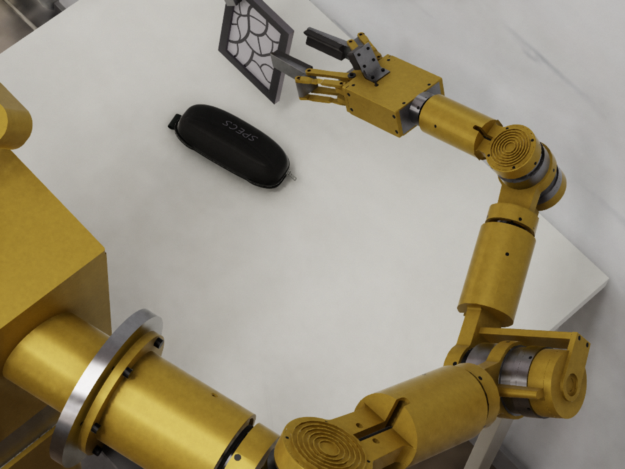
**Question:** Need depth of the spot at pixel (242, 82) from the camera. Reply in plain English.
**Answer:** It's 2.40 m away.

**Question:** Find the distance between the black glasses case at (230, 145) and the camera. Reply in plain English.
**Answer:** Its depth is about 2.28 m.

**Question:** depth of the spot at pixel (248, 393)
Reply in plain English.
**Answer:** Roughly 2.18 m.

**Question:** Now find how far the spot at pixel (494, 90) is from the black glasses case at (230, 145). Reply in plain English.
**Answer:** ~0.36 m

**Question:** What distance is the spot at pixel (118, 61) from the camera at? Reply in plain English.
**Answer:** It's roughly 2.40 m from the lens.

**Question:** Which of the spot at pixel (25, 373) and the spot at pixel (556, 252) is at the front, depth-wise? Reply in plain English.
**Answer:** The spot at pixel (25, 373) is nearer the lens.

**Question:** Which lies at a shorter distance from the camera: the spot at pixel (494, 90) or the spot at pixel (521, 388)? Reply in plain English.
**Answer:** The spot at pixel (521, 388) is in front.

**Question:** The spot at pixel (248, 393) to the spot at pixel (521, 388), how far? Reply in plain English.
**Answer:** Roughly 0.48 m in a straight line.

